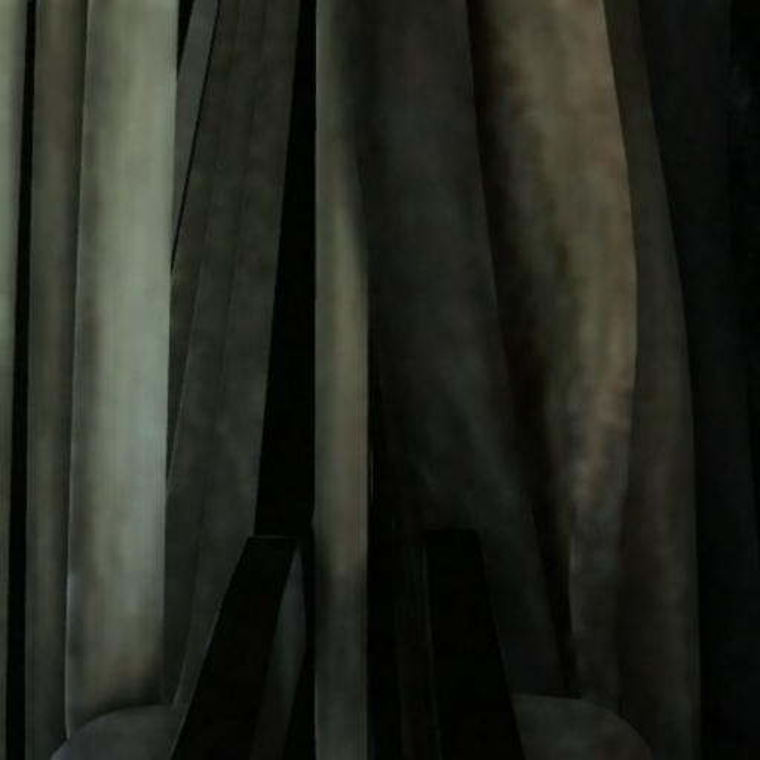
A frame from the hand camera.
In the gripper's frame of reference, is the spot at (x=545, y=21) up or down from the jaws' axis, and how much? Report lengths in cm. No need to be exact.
7 centimeters up in the wrist view.
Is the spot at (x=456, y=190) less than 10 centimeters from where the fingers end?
yes
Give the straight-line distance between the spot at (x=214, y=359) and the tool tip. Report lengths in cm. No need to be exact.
roughly 7 centimeters
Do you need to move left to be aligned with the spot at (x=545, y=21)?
no
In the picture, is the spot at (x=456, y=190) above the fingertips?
Yes.
